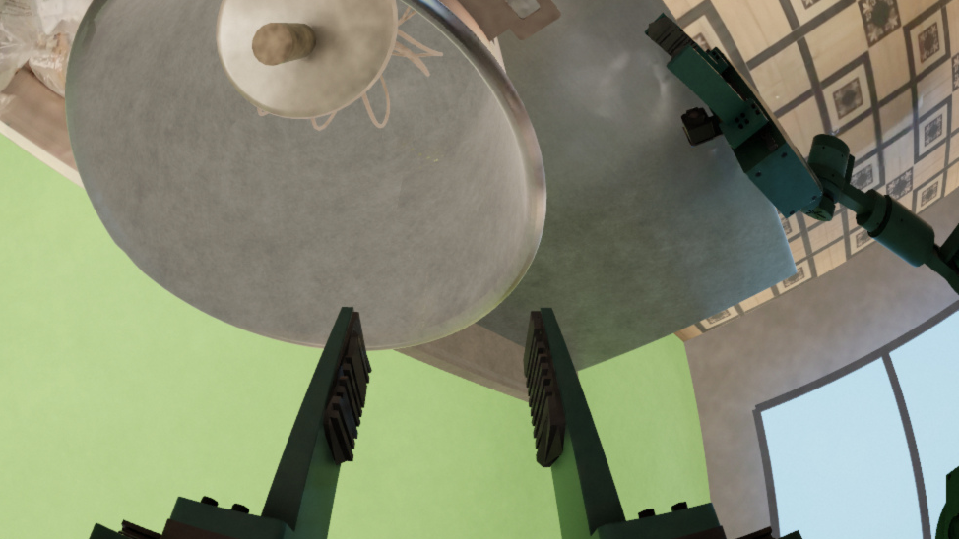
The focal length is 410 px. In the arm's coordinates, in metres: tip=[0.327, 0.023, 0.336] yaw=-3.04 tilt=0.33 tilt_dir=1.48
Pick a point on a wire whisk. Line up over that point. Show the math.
Wire whisk: at (335, 55)
Where the gripper would land: (474, 6)
Gap right in the picture ~ -0.083 m
Gap up in the picture ~ 0.026 m (measured in the arm's xy plane; from this camera angle, the point appears below the landing spot)
Picture right, in the arm's axes = (cos(yaw), sin(yaw)) = (cos(-3.04), sin(-3.04)) = (-0.995, -0.101)
Picture up, in the arm's axes = (-sin(yaw), cos(yaw)) = (0.101, -0.995)
Move = gap right * picture right + gap up * picture up = -0.083 * (-0.995, -0.101) + 0.026 * (0.101, -0.995) = (0.085, -0.017) m
Goal = tip + move = (0.327, 0.023) + (0.085, -0.017) = (0.412, 0.006) m
Distance to move = sqrt(0.085**2 + (-0.017)**2) = 0.087 m
Lined up already (within 0.02 m)? 0.087 >= 0.02, so no
